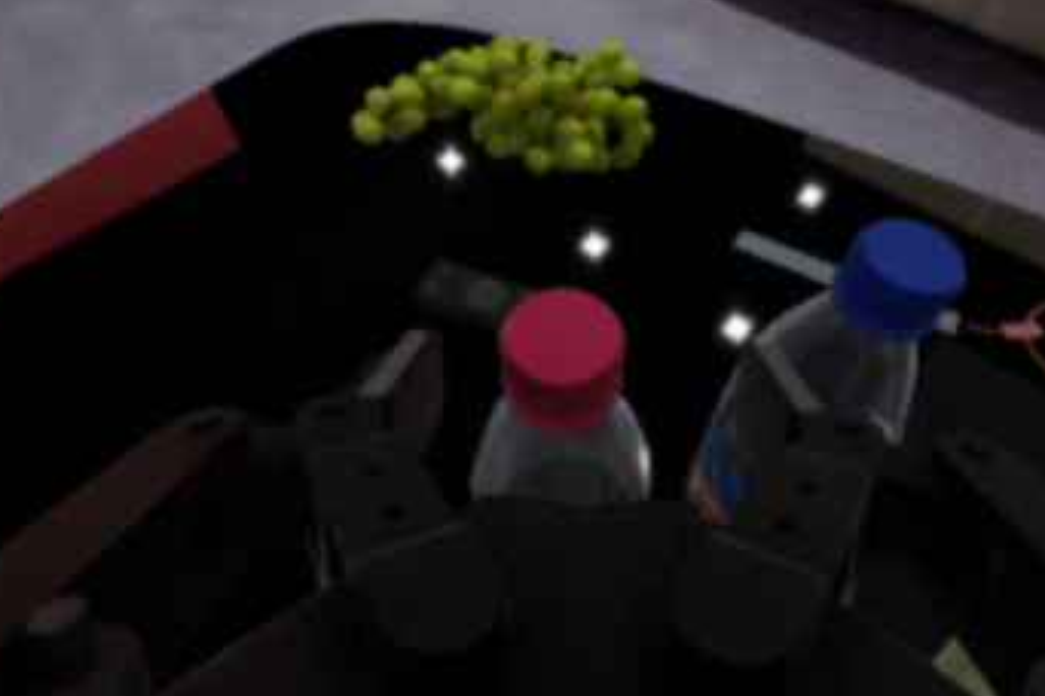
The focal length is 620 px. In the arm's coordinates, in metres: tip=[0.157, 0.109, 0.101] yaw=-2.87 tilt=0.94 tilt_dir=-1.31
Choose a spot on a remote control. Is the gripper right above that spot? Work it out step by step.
Remote control: pixel (462, 297)
Where the gripper would land: (589, 383)
Error right in the image ~ -0.086 m
Error up in the image ~ 0.176 m
Image right, in the arm's axes = (cos(yaw), sin(yaw)) = (cos(-2.87), sin(-2.87)) = (-0.963, -0.268)
Image up, in the arm's axes = (-sin(yaw), cos(yaw)) = (0.268, -0.963)
Move = error right * image right + error up * image up = -0.086 * (-0.963, -0.268) + 0.176 * (0.268, -0.963) = (0.130, -0.146) m
New position = tip + move = (0.157, 0.109) + (0.130, -0.146) = (0.287, -0.037) m
Length of the move = sqrt(0.130**2 + (-0.146)**2) = 0.195 m
Lined up (within 0.02 m)? 0.195 >= 0.02, so no
